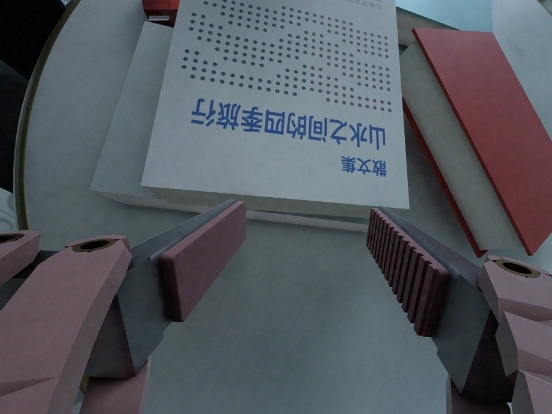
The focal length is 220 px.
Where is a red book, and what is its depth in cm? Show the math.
Location: (483, 179)
Opposite edges: (423, 28), (539, 246)
Size in pixels = sqrt((539 - 423)^2 + (246 - 28)^2) = 247 px
True size ≈ 21.4 cm
Depth = focal length * true size / size in pixels = 220 * 21.4 / 247 = 19.1 cm
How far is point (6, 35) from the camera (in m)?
0.32
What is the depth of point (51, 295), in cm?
2.7
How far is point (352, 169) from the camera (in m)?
0.15
